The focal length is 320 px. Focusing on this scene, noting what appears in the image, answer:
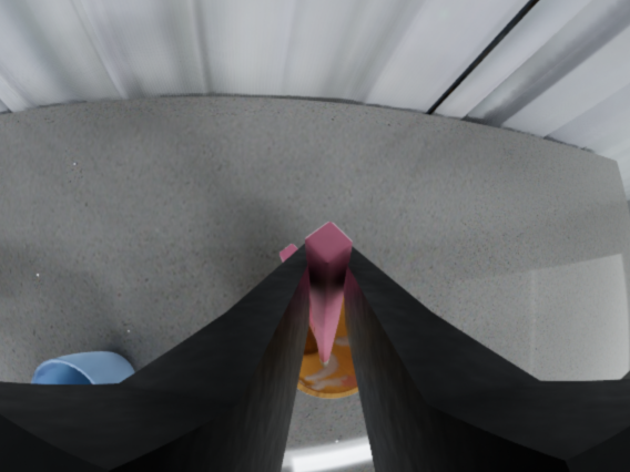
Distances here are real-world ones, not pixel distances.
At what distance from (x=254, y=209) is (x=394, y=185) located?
6.78 inches

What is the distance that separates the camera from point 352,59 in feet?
1.211

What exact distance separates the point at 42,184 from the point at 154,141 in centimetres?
16.0

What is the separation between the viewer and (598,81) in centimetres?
32.1

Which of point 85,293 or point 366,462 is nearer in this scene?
point 85,293

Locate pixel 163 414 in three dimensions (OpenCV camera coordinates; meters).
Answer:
(-0.014, 0.017, 0.025)

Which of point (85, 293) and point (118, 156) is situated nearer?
point (85, 293)

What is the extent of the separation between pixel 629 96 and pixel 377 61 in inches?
21.68

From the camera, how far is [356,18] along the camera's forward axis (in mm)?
287

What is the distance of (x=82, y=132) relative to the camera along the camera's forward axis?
0.997 feet

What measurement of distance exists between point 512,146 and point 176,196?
0.512 m

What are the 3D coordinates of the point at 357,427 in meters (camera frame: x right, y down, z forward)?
(0.048, 0.222, 0.319)

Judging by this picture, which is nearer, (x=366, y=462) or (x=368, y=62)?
(x=366, y=462)

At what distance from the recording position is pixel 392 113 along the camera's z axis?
39.9cm

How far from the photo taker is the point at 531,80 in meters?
0.409

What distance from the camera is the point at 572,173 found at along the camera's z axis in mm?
483

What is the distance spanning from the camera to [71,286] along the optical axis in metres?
0.277
